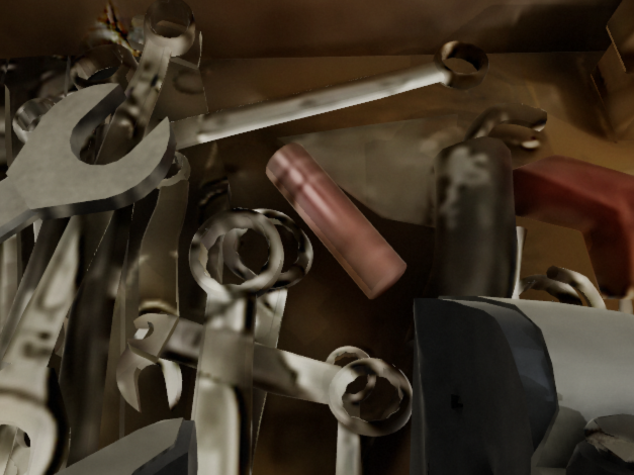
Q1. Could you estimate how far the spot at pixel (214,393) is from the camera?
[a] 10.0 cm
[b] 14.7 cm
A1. b

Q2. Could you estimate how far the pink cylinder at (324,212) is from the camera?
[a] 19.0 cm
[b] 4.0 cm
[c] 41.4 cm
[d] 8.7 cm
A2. a

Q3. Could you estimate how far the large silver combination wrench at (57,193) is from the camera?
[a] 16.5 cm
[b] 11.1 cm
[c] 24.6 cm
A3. a

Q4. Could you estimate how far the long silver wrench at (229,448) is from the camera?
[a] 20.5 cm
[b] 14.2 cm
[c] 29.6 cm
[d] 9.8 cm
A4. b

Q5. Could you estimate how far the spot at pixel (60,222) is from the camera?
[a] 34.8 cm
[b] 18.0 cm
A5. b

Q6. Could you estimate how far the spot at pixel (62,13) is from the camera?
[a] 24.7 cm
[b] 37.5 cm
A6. a

